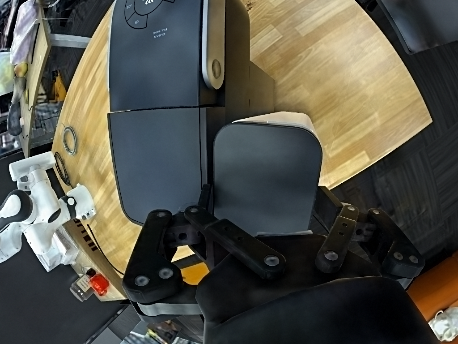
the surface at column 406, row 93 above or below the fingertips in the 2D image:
above
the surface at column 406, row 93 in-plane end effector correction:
343 mm right and 129 mm up
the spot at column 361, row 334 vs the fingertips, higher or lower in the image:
lower
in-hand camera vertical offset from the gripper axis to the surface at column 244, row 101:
73 mm up
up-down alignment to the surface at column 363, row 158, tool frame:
28 mm down
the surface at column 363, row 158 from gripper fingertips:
328 mm
